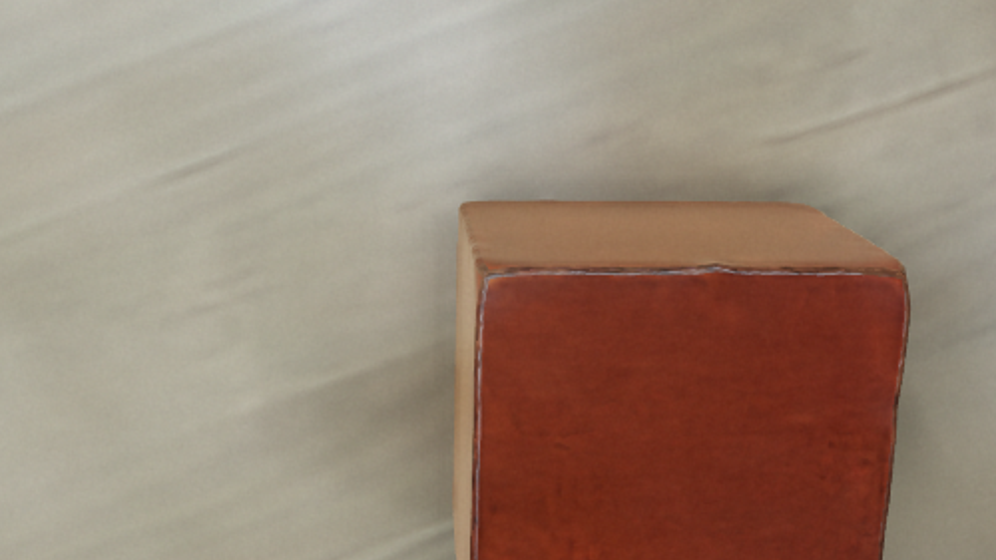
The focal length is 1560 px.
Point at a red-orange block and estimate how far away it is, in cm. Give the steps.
Position in the image: (757, 401)
Opposite edges: (454, 431), (896, 435)
Apparent size = √((896 − 454)² + (435 − 431)²) = 442 px
Real size ≈ 5.3 cm
Depth = focal length × real size ÷ apparent size = 1560 × 5.3 ÷ 442 = 18.7 cm
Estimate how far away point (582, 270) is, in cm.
17.6
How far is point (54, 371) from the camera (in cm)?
22.9
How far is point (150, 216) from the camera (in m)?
0.223
